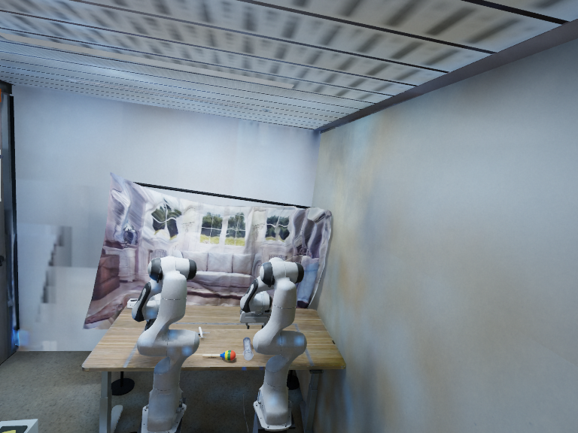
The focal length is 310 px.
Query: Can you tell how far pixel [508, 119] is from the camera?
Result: 0.92 meters
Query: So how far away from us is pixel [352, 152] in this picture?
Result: 2.17 meters
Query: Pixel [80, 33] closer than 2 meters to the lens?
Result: yes
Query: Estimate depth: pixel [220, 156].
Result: 2.95 meters
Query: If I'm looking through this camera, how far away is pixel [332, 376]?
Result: 2.11 meters
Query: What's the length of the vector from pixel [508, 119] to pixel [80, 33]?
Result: 1.49 meters
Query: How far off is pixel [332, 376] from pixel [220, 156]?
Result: 2.11 meters
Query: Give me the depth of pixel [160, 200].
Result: 2.23 meters
